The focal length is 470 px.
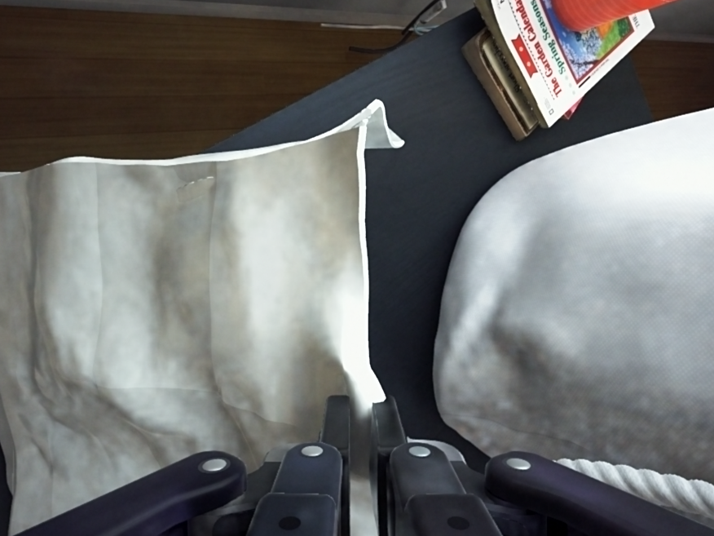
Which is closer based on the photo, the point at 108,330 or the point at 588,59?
the point at 108,330

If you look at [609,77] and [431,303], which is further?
[609,77]

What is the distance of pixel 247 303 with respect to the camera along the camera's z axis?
0.176 meters

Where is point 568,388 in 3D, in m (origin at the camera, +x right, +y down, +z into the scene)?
(0.119, 0.068, 0.271)

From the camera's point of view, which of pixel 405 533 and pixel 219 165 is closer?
pixel 405 533

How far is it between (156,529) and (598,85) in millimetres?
585

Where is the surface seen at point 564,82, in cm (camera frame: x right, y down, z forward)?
(19.4, -17.4, 44.0)

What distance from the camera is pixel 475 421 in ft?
1.208

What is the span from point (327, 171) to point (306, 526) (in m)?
0.114

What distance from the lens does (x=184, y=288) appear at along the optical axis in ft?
0.639

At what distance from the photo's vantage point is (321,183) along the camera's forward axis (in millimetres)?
160

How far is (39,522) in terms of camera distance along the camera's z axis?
10.64 inches

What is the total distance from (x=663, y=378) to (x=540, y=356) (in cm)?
7.7

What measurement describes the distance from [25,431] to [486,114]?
0.437m

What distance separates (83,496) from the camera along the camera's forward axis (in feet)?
0.866

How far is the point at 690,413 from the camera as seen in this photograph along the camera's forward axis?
20.4cm

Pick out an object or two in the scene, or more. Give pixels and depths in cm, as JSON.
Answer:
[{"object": "white book", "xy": [517, 17], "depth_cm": 40.8}]

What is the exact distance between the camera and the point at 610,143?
0.371 m
